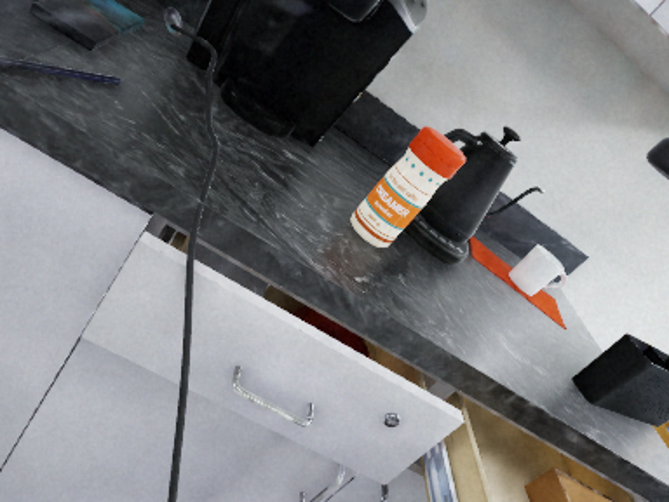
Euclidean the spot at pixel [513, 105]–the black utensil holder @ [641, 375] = 591 millimetres
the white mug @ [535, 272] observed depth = 1031 millimetres
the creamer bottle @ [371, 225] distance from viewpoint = 720 millimetres
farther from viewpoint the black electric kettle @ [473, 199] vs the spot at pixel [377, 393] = the black electric kettle @ [473, 199]
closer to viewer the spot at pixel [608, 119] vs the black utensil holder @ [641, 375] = the black utensil holder @ [641, 375]
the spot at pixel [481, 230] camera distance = 1235 millimetres
